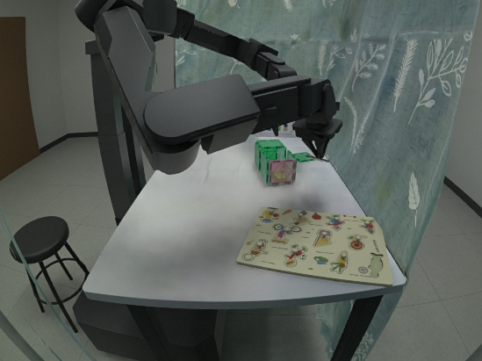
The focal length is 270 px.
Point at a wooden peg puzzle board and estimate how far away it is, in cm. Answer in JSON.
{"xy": [372, 267], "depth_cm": 47.8}
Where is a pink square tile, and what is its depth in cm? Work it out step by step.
Location: (285, 167)
Endpoints: (268, 172), (294, 172)
Size in the image = 294 - 268 = 26 px
Physical size: about 7.5 cm
Distance from the camera = focal length * physical size / size in the image = 270 * 7.5 / 26 = 77.9 cm
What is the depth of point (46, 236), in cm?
85.3
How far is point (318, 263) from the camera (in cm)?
48.4
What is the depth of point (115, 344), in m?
0.790
